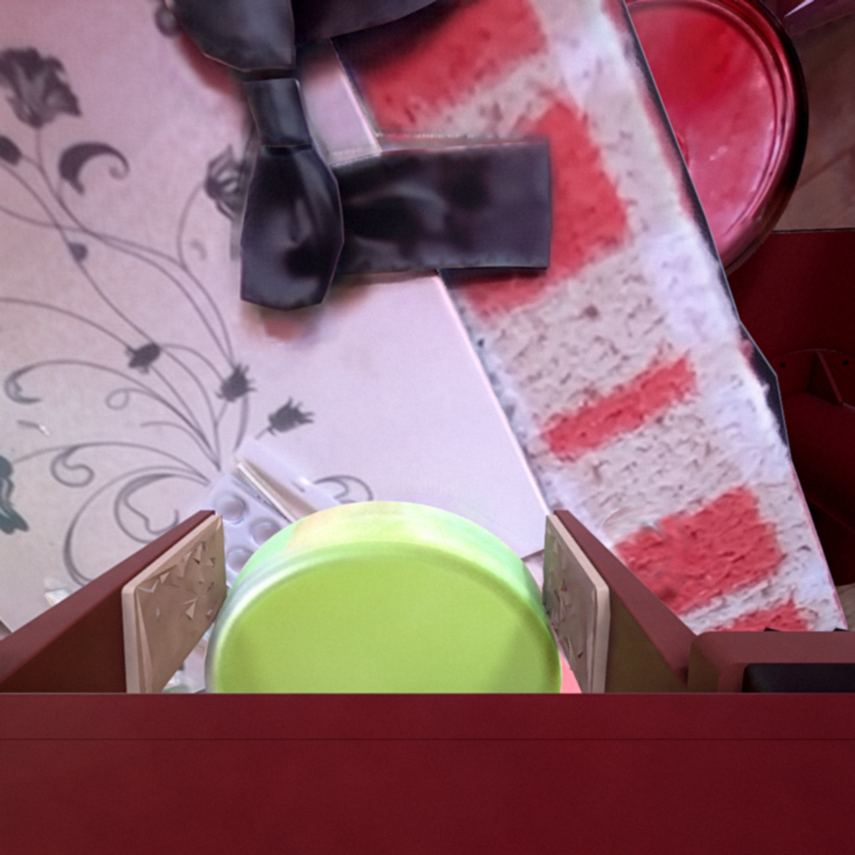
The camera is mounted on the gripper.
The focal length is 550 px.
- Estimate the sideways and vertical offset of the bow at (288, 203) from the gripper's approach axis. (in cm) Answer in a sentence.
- In the end effector's frame, pointing the fingers straight at the bow at (288, 203) calls for a shift of 4.4 cm to the left and 10.4 cm up.
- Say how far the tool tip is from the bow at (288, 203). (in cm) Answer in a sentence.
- The bow at (288, 203) sits 15.3 cm from the gripper's fingertips.
